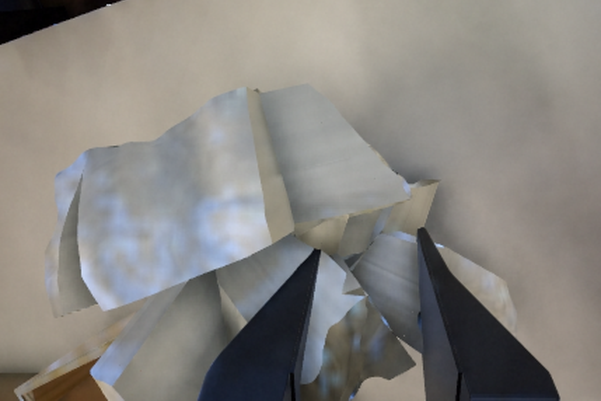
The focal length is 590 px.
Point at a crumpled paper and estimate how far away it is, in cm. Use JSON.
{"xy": [229, 227], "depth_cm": 14.4}
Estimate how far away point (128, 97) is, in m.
0.30
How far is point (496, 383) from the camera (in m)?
0.14
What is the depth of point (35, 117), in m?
0.34
